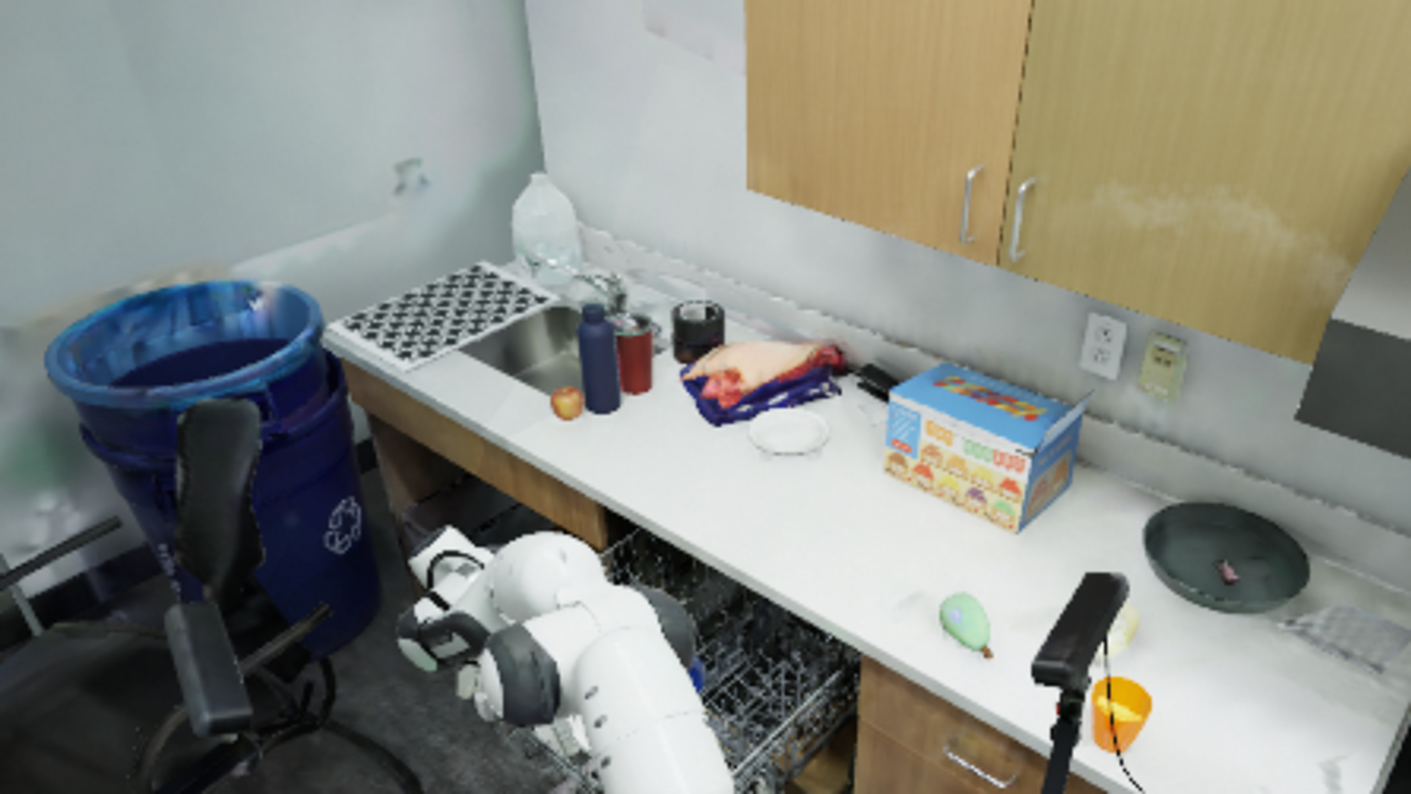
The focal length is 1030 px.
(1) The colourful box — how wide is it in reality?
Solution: 0.33 meters
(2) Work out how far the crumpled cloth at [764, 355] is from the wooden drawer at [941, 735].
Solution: 0.87 meters
